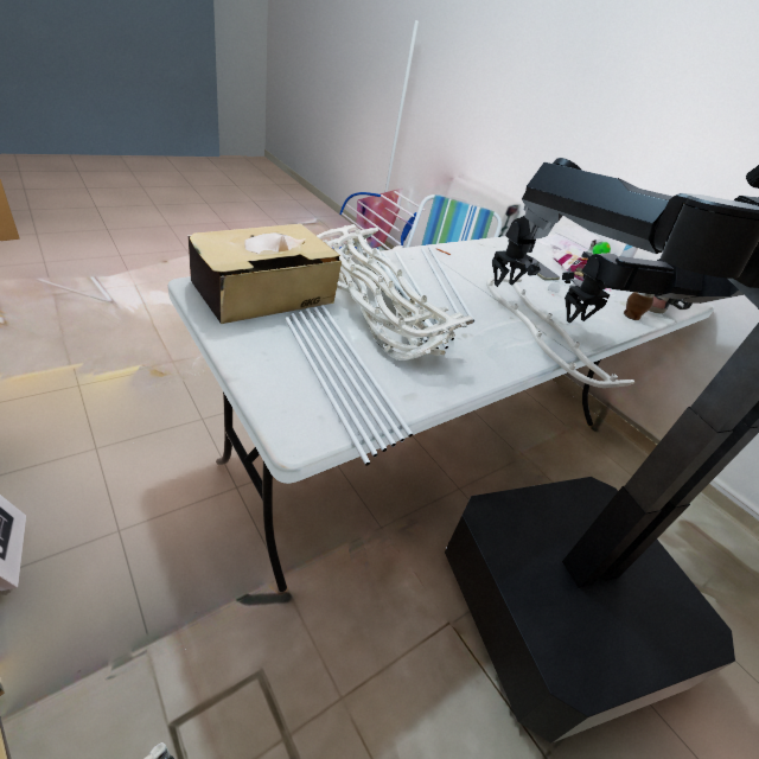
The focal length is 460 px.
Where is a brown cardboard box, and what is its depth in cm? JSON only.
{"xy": [250, 304], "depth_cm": 112.9}
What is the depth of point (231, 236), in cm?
117.7
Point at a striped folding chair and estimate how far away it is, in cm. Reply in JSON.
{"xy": [470, 224], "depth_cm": 229.0}
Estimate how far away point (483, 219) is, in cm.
228.1
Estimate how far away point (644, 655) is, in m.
1.163
